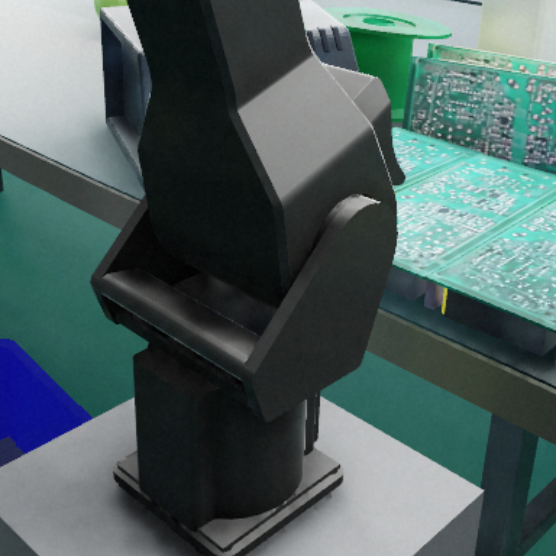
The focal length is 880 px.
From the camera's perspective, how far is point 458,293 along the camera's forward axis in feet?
1.44

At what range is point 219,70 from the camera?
0.24 metres

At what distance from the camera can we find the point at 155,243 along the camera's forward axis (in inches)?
12.60

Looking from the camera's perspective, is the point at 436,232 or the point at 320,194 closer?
the point at 320,194

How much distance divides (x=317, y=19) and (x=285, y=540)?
432 mm

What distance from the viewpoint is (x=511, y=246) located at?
47.3 cm

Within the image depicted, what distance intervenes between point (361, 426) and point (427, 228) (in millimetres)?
153

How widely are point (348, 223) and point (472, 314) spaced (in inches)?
7.44

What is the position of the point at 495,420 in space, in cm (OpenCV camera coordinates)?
(23.1, 15.1, 95.2)

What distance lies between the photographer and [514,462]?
0.95 metres

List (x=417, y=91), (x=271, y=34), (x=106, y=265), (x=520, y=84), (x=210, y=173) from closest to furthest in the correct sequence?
(x=271, y=34), (x=210, y=173), (x=106, y=265), (x=520, y=84), (x=417, y=91)

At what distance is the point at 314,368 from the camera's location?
28.2 cm

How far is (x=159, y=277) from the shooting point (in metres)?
0.33

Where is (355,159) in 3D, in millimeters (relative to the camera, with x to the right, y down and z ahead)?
(24, -37, 270)

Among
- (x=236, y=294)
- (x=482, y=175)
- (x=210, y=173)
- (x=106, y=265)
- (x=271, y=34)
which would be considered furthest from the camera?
(x=482, y=175)

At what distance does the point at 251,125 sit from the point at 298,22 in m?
0.03

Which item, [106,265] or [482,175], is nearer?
[106,265]

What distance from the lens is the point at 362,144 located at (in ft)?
0.89

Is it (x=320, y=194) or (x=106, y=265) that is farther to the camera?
(x=106, y=265)

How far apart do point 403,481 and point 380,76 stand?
460mm

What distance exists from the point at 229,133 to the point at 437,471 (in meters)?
0.17

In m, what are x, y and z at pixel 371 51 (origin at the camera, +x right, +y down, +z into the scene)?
(0.078, -0.190, 0.725)

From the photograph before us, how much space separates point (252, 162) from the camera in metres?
0.25
